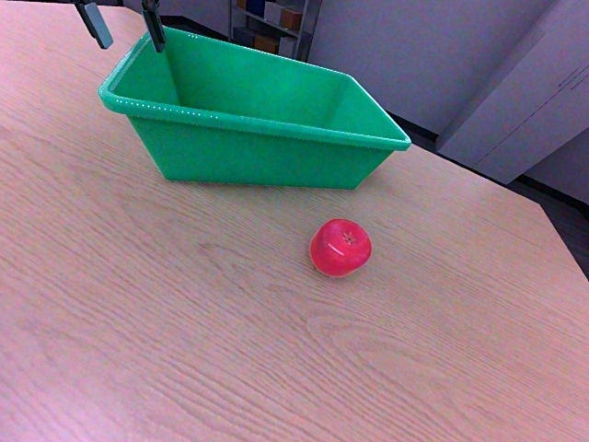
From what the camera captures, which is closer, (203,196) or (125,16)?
(203,196)

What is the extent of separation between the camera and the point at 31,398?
0.498 ft

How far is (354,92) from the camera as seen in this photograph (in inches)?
17.66

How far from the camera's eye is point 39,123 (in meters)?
0.315

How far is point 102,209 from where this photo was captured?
10.07 inches

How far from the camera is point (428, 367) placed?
0.238m

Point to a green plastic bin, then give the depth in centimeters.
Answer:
(236, 96), 45.1 centimeters

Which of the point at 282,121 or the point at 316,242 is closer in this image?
the point at 316,242

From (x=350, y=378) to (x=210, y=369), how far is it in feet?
0.467

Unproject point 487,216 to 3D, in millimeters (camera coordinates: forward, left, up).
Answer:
(487, -469, 10)

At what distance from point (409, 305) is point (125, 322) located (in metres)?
0.337

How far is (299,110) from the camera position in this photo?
0.504 metres

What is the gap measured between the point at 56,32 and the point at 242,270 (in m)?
0.802

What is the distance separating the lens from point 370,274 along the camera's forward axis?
29.8cm

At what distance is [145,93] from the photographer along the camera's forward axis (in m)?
0.277

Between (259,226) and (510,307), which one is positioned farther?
(510,307)

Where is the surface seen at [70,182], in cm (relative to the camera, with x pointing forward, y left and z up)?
(26.7, 29.9, 5.1)

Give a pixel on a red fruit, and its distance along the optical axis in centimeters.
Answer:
(354, 248), 23.1 centimeters

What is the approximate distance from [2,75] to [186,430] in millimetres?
648
